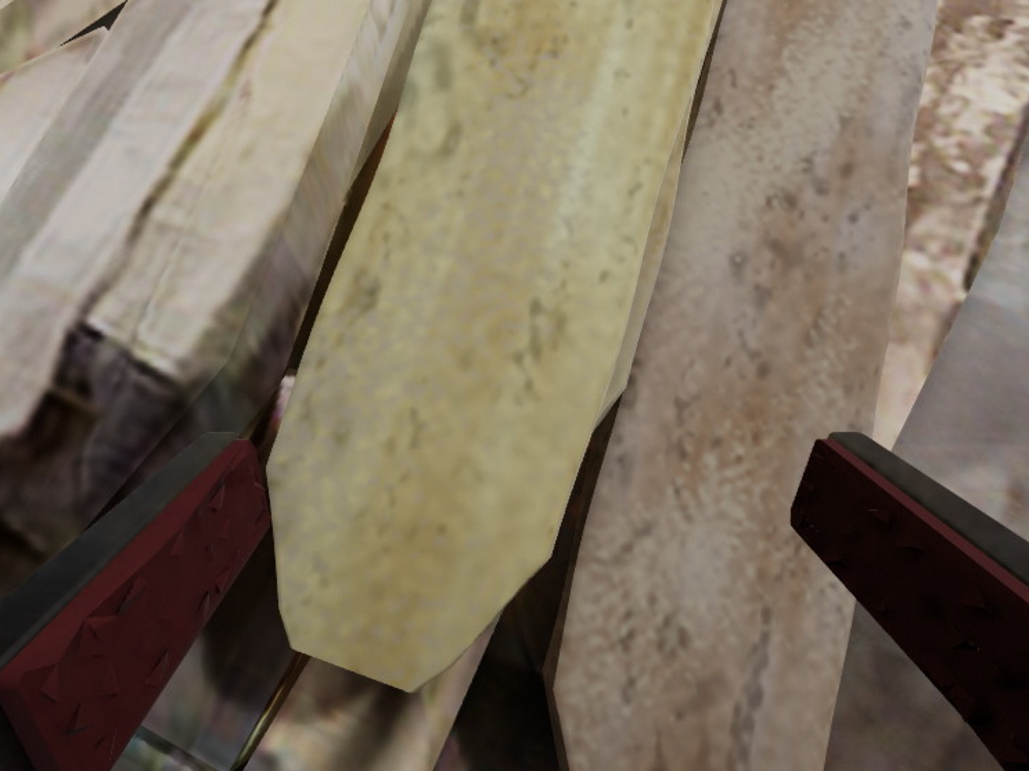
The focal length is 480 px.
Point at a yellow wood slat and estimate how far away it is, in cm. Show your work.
Location: (387, 411)
Endpoints: (335, 269), (614, 364)
Span in the image = √((614 − 335)² + (364 − 269)²) = 295 px
True span ≈ 8.1 cm
Depth = focal length × true span / span in the image = 480 × 8.1 / 295 = 13.2 cm
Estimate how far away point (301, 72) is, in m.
0.160
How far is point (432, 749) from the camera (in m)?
0.158
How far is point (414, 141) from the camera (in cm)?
14.0
